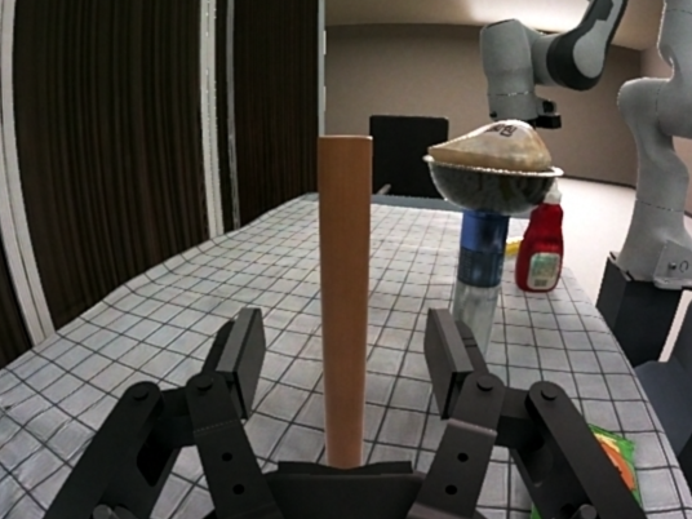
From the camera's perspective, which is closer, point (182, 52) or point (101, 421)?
point (101, 421)

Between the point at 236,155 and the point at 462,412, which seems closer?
the point at 462,412

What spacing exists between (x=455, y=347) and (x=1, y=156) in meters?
0.54

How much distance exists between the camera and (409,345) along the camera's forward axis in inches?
17.24

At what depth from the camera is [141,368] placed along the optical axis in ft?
1.26

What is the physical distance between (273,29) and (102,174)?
3.362 ft

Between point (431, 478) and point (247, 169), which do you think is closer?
point (431, 478)

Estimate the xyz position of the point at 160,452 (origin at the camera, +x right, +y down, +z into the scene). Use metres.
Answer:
(-0.055, 0.058, 0.100)

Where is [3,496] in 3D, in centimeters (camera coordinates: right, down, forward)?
(-27.5, 18.9, 19.0)

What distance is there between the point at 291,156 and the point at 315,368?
1245mm

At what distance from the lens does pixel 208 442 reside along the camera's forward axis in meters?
0.08

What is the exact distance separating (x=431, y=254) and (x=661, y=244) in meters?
0.45

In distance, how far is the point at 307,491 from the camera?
0.245ft

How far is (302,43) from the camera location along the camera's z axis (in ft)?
4.62

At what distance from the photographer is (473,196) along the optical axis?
31.2 centimetres

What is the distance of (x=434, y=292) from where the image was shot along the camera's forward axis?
569 mm

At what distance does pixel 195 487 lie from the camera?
24.7cm

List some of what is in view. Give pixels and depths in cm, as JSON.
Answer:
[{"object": "reddish-brown rod", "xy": [338, 384], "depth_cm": 21.8}, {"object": "metal bowl", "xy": [504, 194], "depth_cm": 29.8}, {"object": "red bottle", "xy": [548, 256], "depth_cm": 53.5}]
